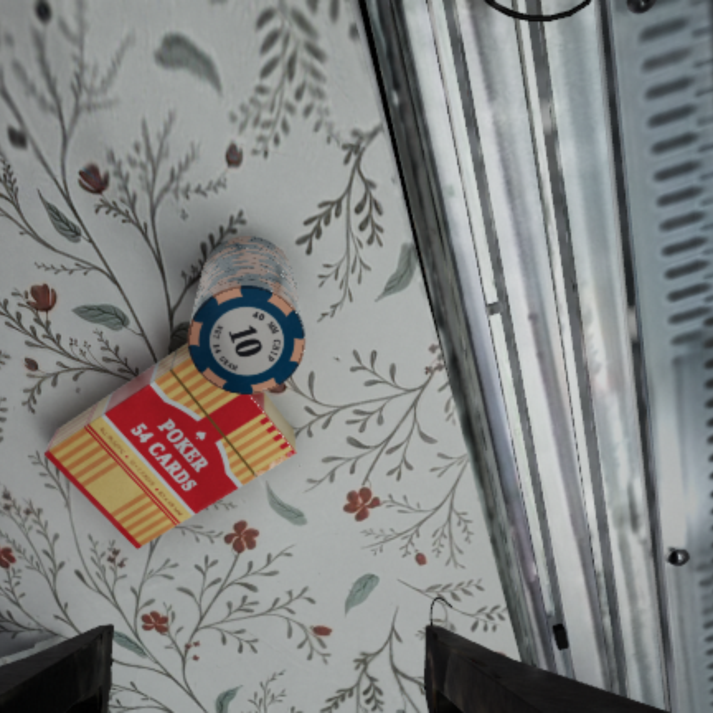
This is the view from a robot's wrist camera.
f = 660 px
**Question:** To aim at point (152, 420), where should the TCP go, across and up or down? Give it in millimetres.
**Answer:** Left 51 millimetres and up 22 millimetres

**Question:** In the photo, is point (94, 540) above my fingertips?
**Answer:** Yes

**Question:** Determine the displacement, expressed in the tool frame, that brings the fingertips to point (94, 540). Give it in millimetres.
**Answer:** Left 91 millimetres, down 52 millimetres and forward 178 millimetres

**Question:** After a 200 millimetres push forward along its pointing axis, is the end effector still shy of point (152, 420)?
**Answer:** No

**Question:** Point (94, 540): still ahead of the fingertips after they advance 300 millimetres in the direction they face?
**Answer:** No

